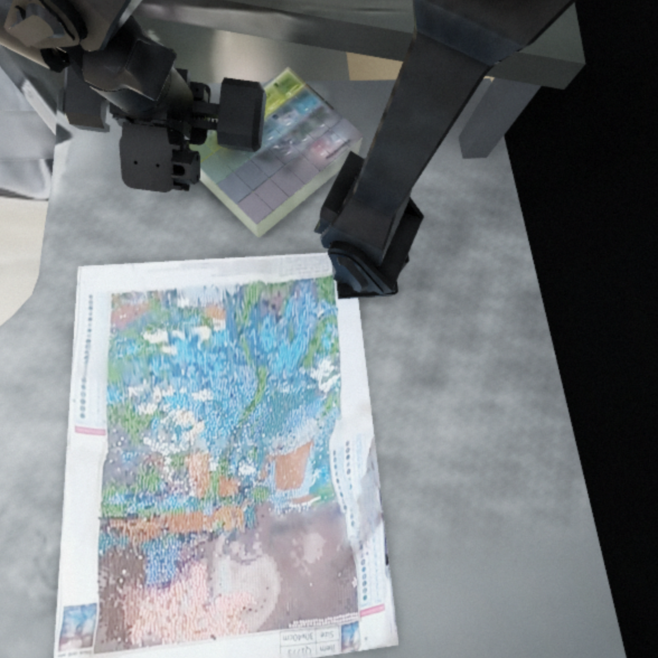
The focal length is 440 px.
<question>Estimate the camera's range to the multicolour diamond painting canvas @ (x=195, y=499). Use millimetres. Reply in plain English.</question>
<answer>Along the camera's viewing axis, the multicolour diamond painting canvas @ (x=195, y=499) is 430 millimetres out.</answer>
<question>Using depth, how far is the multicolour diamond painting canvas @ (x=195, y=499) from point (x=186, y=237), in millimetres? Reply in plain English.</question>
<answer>distance from the multicolour diamond painting canvas @ (x=195, y=499) to point (x=186, y=237) is roughly 275 millimetres</answer>
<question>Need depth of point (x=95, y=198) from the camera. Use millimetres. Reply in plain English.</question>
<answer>By my estimate, point (x=95, y=198) is 489 millimetres from the camera.</answer>
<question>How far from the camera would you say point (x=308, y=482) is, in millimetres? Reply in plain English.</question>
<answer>Point (x=308, y=482) has a depth from the camera of 443 millimetres.</answer>
